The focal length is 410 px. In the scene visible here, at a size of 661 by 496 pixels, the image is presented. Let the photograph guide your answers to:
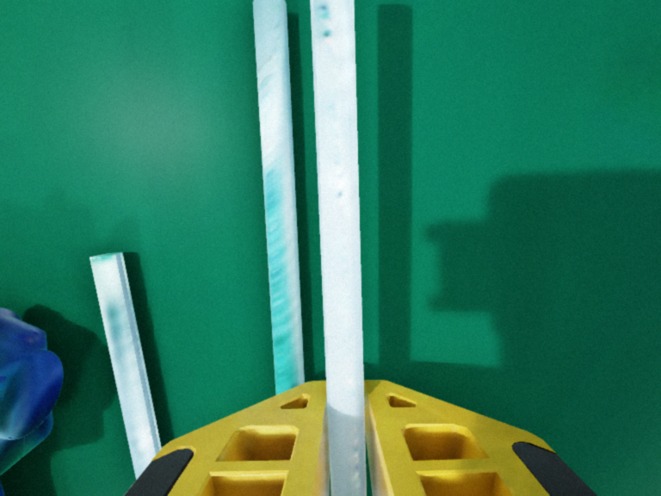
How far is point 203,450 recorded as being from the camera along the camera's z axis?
6.4cm

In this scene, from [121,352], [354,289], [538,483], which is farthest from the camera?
[121,352]

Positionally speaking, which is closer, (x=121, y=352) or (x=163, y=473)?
(x=163, y=473)

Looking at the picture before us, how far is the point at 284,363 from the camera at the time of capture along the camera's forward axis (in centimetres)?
10.0

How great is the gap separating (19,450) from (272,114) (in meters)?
0.098

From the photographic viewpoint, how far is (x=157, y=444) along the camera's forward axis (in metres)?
0.107

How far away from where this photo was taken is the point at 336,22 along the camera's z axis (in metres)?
0.066

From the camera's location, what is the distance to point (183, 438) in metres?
0.068

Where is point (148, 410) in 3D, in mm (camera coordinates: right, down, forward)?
(-47, 42, 105)

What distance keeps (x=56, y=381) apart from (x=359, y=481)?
0.079 m

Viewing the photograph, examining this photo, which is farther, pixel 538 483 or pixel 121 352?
pixel 121 352

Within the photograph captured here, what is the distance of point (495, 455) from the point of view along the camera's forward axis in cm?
6.0

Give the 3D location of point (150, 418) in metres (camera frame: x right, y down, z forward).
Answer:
(-0.047, 0.044, 0.106)

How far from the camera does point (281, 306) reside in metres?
0.098

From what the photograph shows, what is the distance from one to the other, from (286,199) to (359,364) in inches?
1.62

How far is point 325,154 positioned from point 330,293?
0.080 feet

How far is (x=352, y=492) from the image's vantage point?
0.080 m
